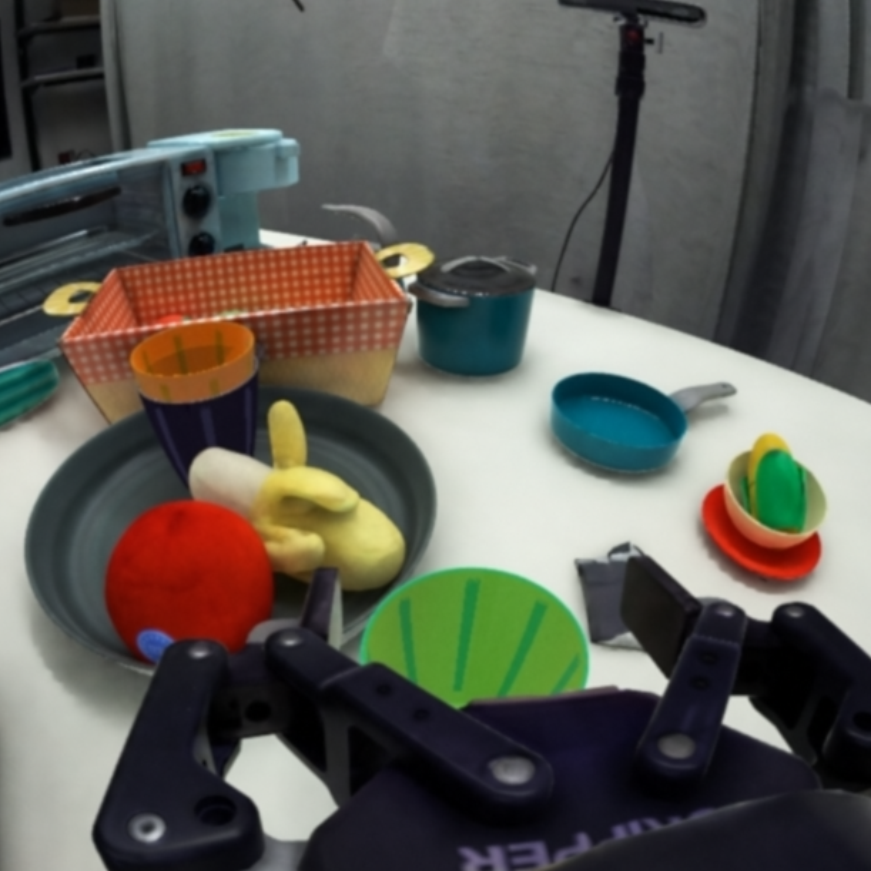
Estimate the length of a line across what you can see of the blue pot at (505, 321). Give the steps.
Real size ≈ 10.4 cm
Edges: (416, 324), (527, 333)
Apparent size = √((527 - 416)² + (333 - 324)²) = 111 px
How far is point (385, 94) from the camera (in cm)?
114.5
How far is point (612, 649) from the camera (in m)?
0.259
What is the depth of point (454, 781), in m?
0.066
